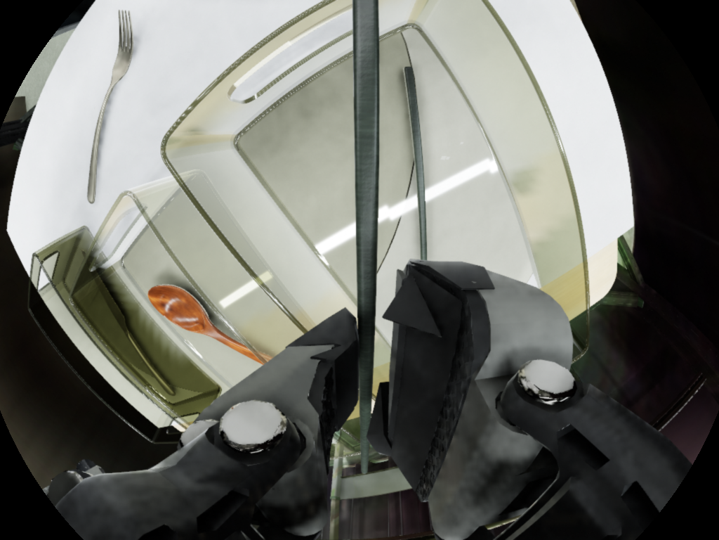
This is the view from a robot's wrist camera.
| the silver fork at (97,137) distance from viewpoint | 13cm |
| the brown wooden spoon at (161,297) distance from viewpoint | 20cm |
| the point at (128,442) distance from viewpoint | 74cm |
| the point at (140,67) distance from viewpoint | 12cm |
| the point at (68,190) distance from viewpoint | 16cm |
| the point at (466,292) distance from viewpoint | 4cm |
